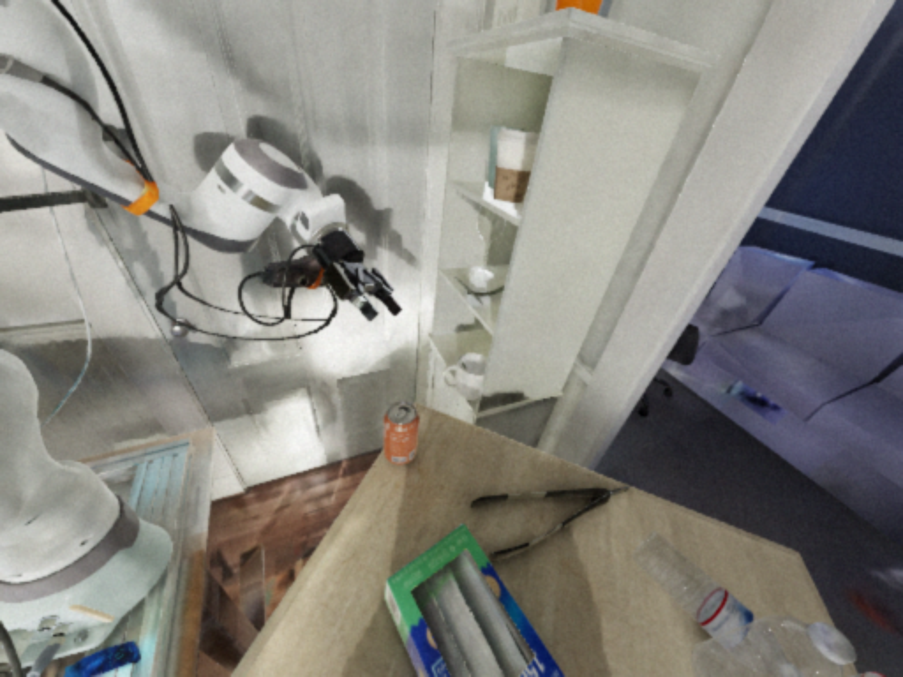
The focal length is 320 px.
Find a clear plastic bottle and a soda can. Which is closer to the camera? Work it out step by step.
Clear plastic bottle: at (727, 616), depth ≈ 43.3 cm
Soda can: at (406, 438), depth ≈ 56.3 cm
Comparison: 43.3 < 56.3
Answer: clear plastic bottle
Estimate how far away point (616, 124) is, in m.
0.52
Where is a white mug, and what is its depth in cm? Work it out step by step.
Location: (470, 381)
Edge pixels: (458, 394), (468, 352)
Apparent size = √((468 − 458)² + (394 − 352)²) = 43 px
Real size ≈ 11.8 cm
Distance from the camera = focal length × real size / apparent size = 320 × 11.8 / 43 = 87.8 cm
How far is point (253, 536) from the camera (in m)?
1.27
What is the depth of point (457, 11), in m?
0.76
